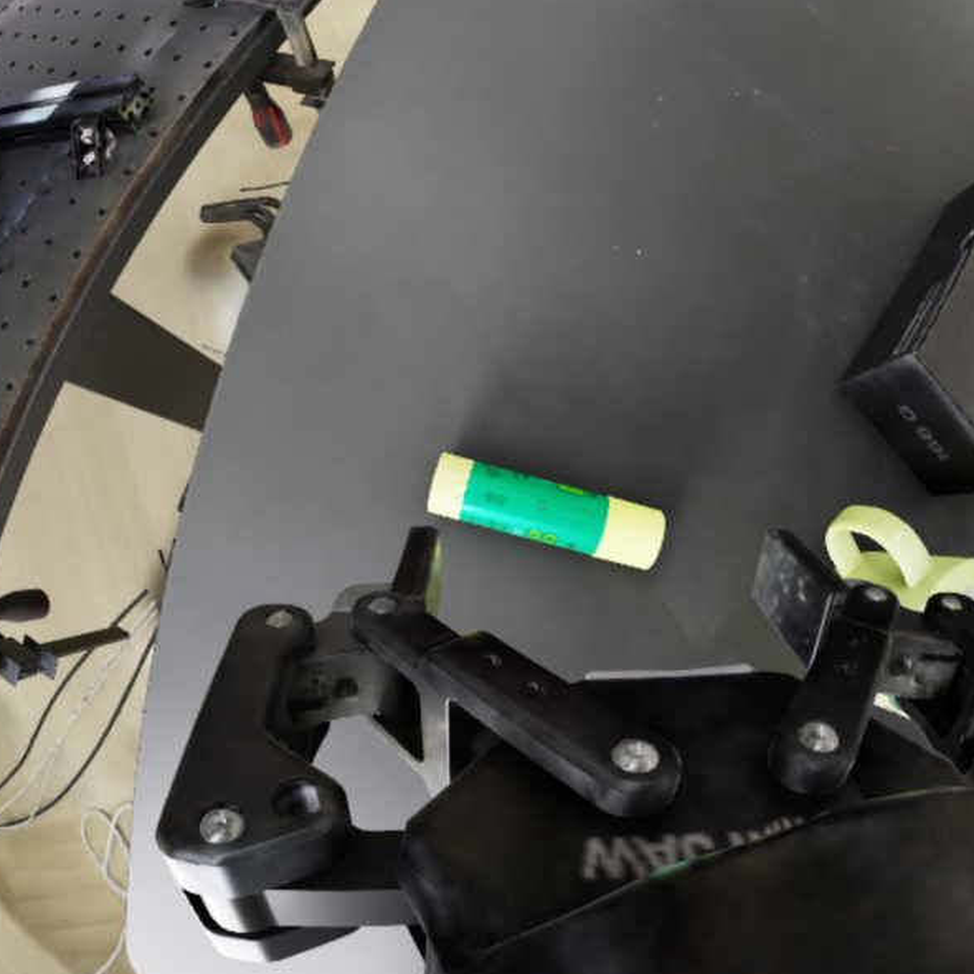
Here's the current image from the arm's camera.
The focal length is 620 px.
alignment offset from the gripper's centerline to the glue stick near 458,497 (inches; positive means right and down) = (-1.8, 1.3)
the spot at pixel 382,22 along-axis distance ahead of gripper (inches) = 10.9
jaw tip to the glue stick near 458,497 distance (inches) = 5.2
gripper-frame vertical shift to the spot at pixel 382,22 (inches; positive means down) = -10.1
